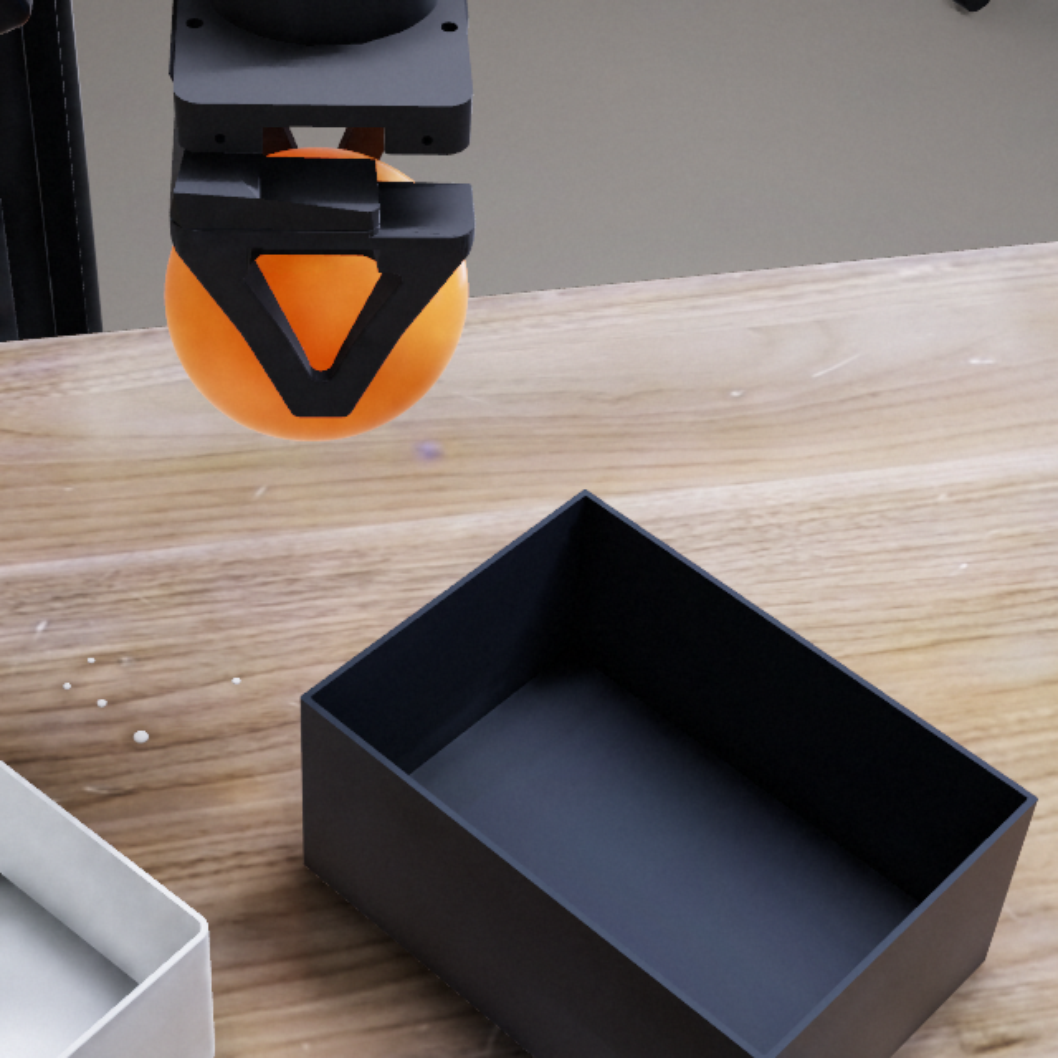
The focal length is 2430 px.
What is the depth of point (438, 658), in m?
0.686
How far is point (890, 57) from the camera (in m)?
2.525
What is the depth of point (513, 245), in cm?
227.3
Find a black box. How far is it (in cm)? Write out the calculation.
Location: (643, 825)
Edge pixels: (372, 644), (925, 1022)
Span in pixels = √((925 - 372)² + (1022 - 644)²) = 670 px
Actual span ≈ 18.0 cm
Depth = focal length × actual span / span in pixels = 2430 × 18.0 / 670 = 65.3 cm
